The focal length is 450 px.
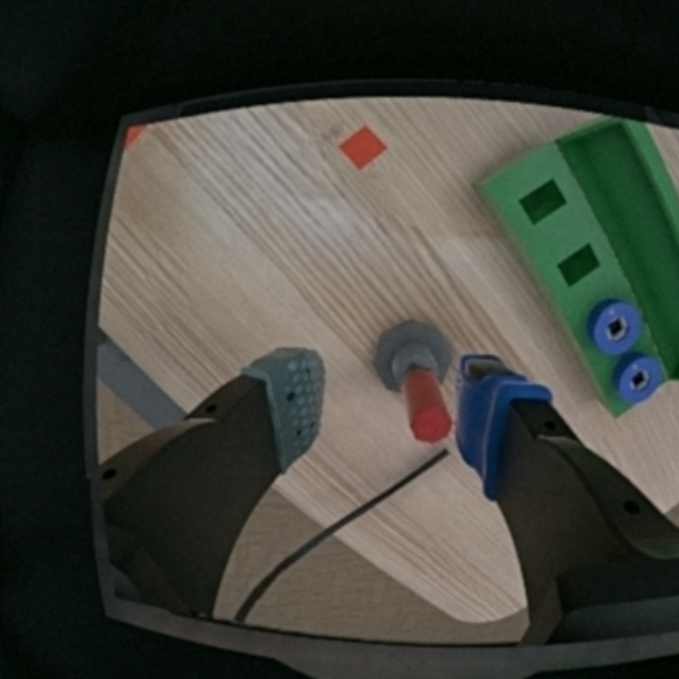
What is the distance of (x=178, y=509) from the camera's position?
74 millimetres

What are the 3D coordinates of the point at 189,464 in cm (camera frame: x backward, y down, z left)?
(-7.8, 2.2, 2.8)

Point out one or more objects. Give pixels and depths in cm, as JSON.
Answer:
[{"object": "blue wheel", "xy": [613, 322], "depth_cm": 23.0}, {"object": "grey stand", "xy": [413, 348], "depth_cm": 25.6}]

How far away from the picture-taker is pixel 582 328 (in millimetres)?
235

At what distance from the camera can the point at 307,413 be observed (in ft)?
0.38

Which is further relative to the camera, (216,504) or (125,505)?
(216,504)

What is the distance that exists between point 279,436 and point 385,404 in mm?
189

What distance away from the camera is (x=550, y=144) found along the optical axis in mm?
203

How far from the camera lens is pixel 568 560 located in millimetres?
59

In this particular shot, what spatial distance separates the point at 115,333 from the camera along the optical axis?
28.1 centimetres

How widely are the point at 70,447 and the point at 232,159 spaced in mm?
256

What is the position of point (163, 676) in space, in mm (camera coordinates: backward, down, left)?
(-14, 14, 8)

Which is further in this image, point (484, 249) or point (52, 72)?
point (484, 249)

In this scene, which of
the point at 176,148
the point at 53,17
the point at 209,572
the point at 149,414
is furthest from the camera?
the point at 149,414

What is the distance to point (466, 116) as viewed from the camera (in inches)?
9.00

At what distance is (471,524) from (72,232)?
35.9cm

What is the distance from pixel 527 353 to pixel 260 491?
0.22m

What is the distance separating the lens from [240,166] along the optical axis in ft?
0.80
